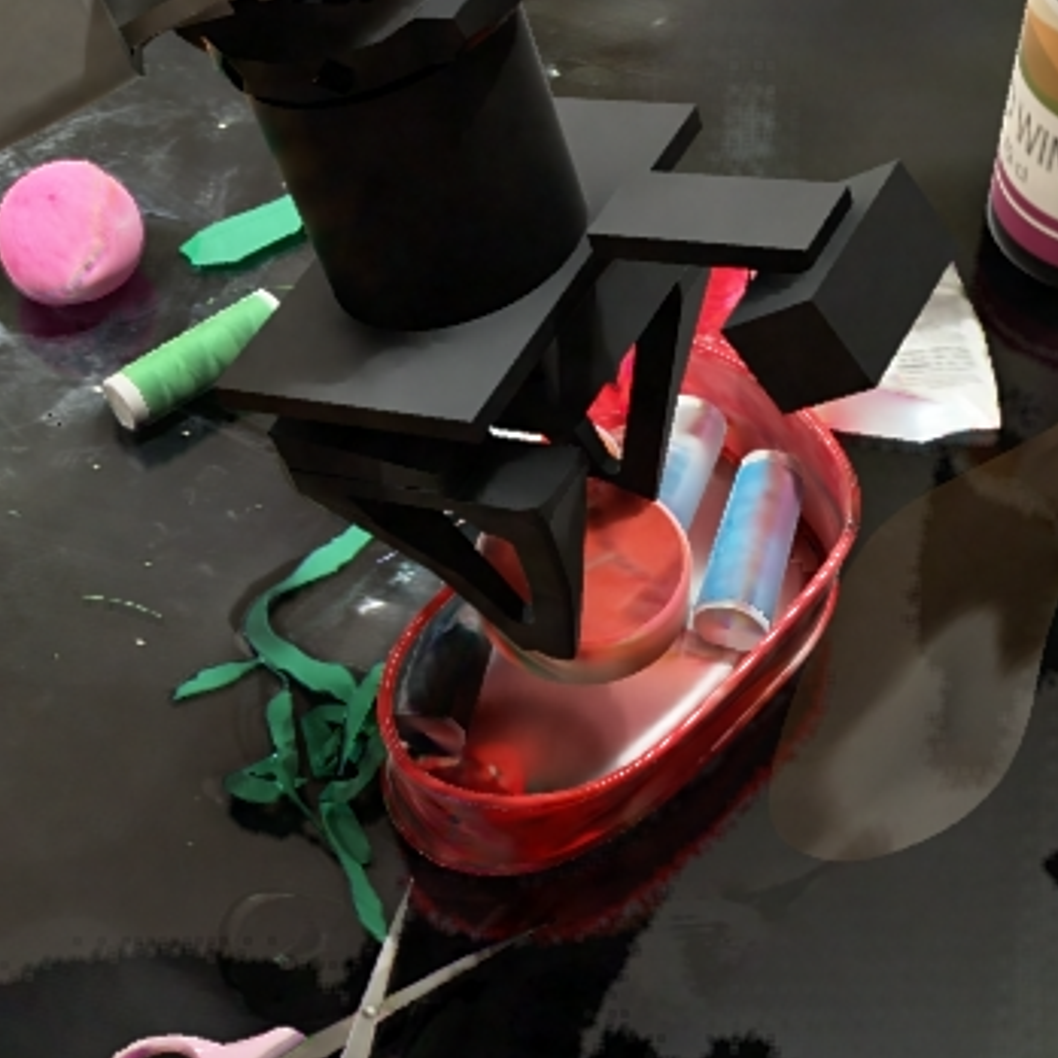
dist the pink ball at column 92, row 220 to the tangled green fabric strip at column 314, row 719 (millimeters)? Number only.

176

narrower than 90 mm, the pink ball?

yep

